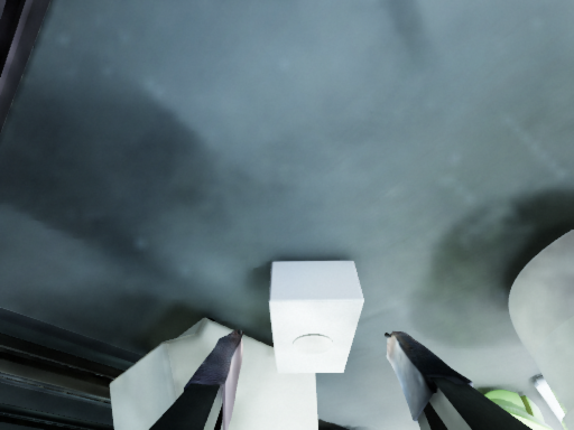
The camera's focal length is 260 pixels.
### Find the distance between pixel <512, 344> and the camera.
173 mm

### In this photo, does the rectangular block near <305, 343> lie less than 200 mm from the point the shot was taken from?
yes

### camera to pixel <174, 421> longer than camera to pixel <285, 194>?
no

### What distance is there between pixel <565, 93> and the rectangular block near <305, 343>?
130 mm

